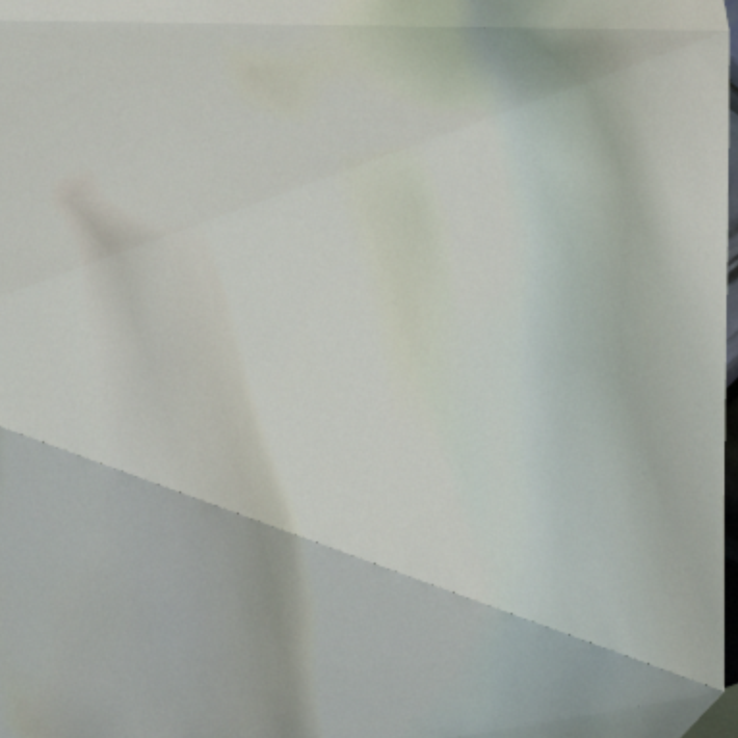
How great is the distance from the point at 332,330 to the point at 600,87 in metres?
0.04

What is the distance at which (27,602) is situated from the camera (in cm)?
7.8

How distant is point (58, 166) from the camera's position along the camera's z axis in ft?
0.27

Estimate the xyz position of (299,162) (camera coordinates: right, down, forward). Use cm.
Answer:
(-0.6, -1.8, 8.9)

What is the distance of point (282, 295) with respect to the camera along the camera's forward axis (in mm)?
83

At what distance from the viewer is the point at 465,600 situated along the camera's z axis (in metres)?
0.08

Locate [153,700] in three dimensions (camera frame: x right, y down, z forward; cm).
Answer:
(-1.8, 2.8, 8.3)

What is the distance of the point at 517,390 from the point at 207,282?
28 mm

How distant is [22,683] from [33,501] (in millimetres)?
18

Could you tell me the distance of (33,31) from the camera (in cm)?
9.1

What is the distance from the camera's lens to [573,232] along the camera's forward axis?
0.10m

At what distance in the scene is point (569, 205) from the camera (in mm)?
97

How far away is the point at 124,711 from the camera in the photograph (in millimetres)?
83

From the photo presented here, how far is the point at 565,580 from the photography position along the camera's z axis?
8.4cm

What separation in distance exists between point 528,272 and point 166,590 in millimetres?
42

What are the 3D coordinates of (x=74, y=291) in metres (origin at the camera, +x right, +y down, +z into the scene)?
(-0.023, -0.006, 0.077)

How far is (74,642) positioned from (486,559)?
0.112 ft
